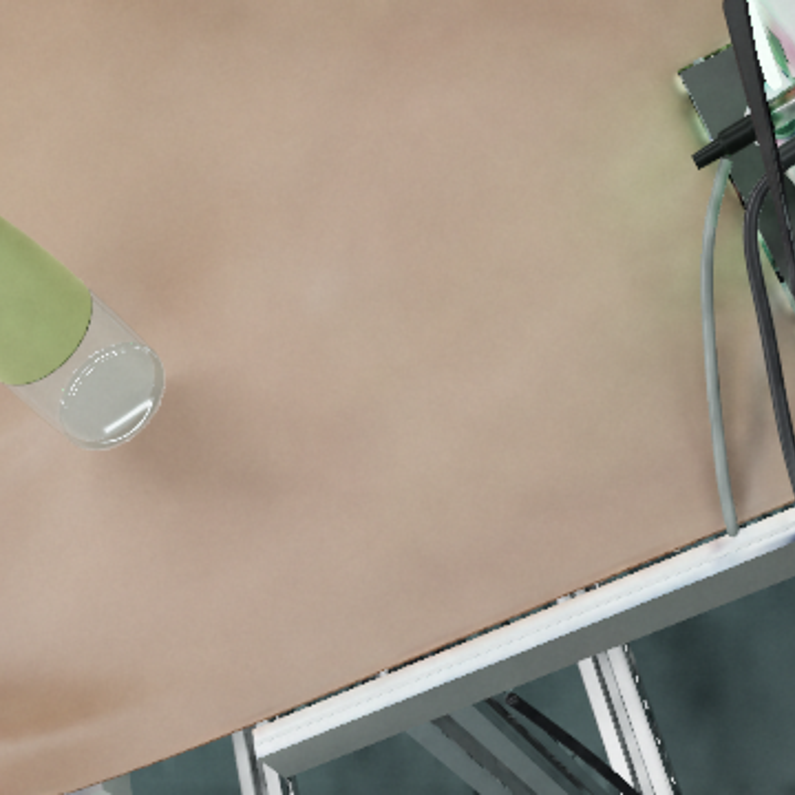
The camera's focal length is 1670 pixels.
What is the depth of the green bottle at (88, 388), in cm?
94.5
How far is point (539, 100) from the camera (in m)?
0.931
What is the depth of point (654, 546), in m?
0.760
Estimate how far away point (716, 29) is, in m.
0.890
